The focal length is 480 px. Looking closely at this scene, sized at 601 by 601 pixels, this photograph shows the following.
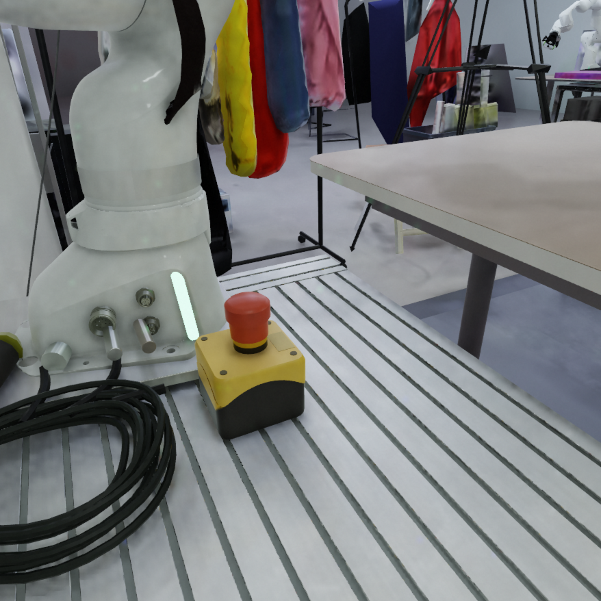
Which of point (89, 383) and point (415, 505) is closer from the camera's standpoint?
point (415, 505)

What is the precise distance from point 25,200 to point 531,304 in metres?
2.011

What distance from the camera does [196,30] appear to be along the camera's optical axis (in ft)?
1.160

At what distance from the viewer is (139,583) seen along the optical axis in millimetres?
280

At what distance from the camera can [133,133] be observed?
39.4 cm

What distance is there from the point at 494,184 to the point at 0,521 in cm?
56.7

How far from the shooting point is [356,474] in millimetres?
352

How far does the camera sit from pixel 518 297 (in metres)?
2.208

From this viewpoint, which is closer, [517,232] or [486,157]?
[517,232]

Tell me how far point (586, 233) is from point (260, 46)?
64.34 inches

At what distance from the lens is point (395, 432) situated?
39.1 cm

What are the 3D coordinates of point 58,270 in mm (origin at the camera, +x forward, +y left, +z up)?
(444, 228, 28)

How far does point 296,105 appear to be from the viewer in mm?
1816

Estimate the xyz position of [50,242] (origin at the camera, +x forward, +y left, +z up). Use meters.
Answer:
(1.505, 0.797, 0.183)

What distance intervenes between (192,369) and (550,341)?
5.871 feet

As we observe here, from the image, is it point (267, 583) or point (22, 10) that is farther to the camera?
point (22, 10)

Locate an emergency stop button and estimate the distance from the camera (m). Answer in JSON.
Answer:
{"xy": [242, 364], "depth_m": 0.377}

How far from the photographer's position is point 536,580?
0.916 ft
